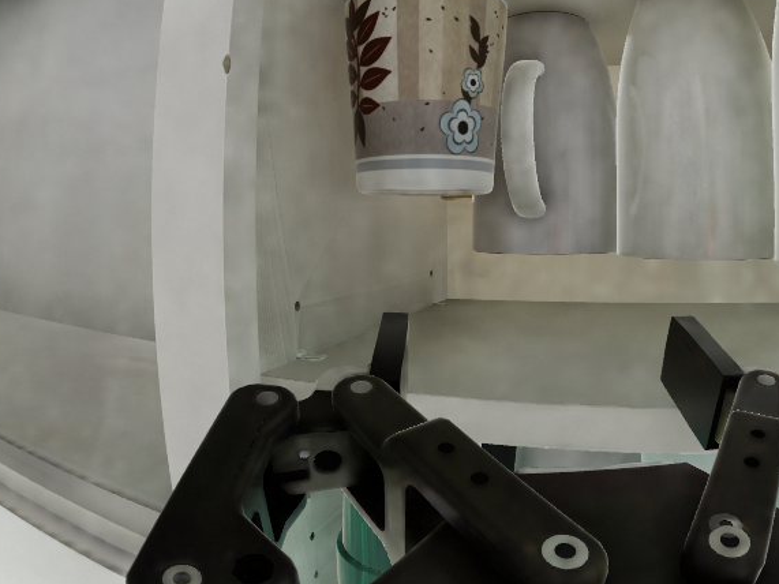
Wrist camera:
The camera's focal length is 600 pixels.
**Question:** how far forward along the tool axis is the point at (x=137, y=475) relative to the finger tips
Answer in cm. Roughly is fine. Answer in a sentence.
**Answer:** Along the tool axis, the point at (x=137, y=475) sits beyond the tool tip by 8 centimeters.

**Question:** how far forward along the tool axis is the point at (x=441, y=108) relative to the finger tips
Answer in cm. Roughly is fine. Answer in a sentence.
**Answer:** Along the tool axis, the point at (x=441, y=108) sits beyond the tool tip by 12 centimeters.

**Question:** Where does the point at (x=441, y=108) sit, left or right, with respect to the gripper? Answer in a sentence.
**Answer:** Aligning the TCP with the point at (x=441, y=108) requires a shift to the left.

**Question:** Which direction and how far sideways to align the fingertips with the point at (x=137, y=475) (cm)? Roughly is fine. Answer in a sentence.
**Answer:** The lateral move that lines the hand up with the point at (x=137, y=475) is 20 centimeters to the left.

